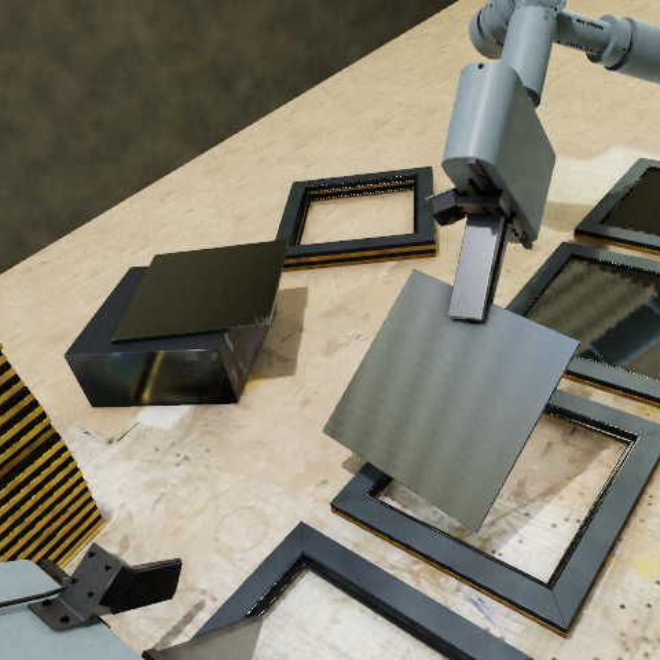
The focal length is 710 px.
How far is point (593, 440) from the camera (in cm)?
61.1
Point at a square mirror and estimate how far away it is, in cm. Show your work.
Location: (488, 373)
Opposite edges: (399, 482), (496, 305)
Apparent size = sqrt((496 - 399)^2 + (482 - 305)^2) = 202 px
True size: about 15.9 cm
Distance from the camera = focal length * true size / apparent size = 710 * 15.9 / 202 = 55.9 cm
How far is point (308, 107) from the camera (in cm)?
136.5
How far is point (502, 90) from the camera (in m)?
0.538
